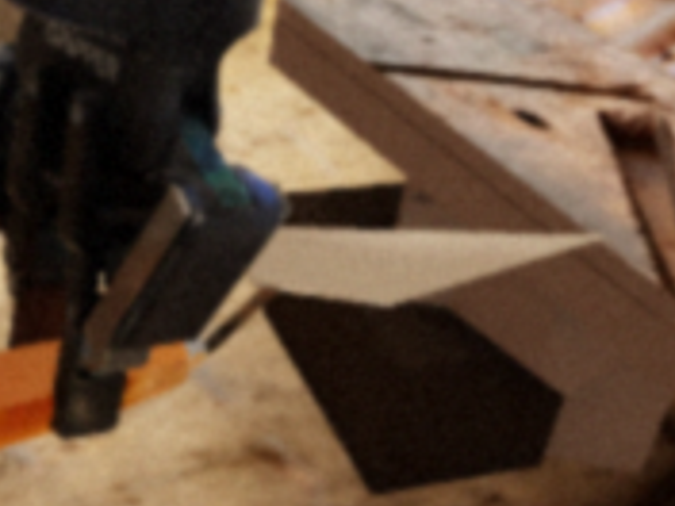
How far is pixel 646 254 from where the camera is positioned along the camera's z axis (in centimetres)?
58.9

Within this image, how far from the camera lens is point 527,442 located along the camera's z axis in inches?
29.89

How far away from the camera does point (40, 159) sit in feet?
1.142

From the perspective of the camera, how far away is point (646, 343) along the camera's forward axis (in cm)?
58.7

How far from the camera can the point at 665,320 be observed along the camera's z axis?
22.66 inches

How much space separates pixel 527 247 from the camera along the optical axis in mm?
489

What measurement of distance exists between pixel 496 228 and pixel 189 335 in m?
0.328

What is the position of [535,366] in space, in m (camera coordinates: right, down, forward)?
(0.107, 0.062, 0.693)

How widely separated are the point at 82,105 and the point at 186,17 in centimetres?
3.9

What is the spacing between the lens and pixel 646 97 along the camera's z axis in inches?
27.58

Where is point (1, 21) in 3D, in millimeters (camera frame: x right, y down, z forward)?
(-288, -199, 1044)

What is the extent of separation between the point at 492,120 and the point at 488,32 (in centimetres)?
9.4

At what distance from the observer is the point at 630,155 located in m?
0.680

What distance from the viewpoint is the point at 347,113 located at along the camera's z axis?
0.708 m

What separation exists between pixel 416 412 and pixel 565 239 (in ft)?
0.718

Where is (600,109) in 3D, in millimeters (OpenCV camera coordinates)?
(138, -76, 683)
